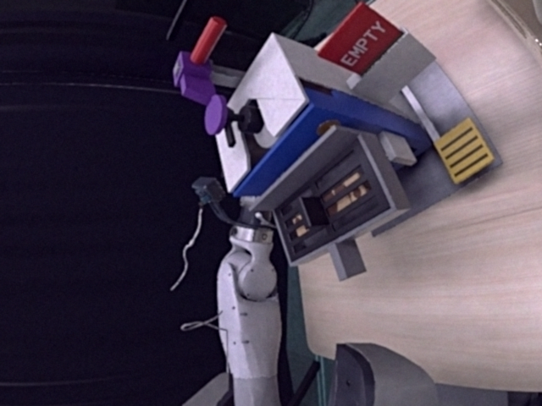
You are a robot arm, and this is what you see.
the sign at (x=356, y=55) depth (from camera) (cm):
21.1
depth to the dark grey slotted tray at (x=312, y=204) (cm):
24.2
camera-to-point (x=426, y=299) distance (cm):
32.3
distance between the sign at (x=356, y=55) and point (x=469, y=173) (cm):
17.0
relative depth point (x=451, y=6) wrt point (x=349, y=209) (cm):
3.4
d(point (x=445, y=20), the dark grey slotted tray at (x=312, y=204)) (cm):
32.0
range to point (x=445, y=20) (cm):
27.2
